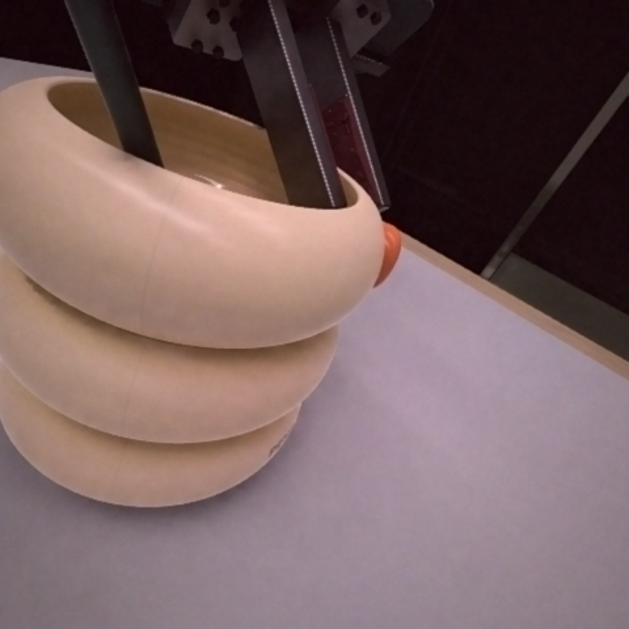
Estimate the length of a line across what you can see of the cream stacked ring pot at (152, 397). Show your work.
Actual size ~ 12.6 cm
Edges: (36, 467), (228, 114)
Size in the image = sqrt((228 - 36)**2 + (467 - 114)**2) = 402 px
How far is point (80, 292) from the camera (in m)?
0.06
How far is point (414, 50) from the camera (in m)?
1.24
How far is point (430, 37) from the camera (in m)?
1.24
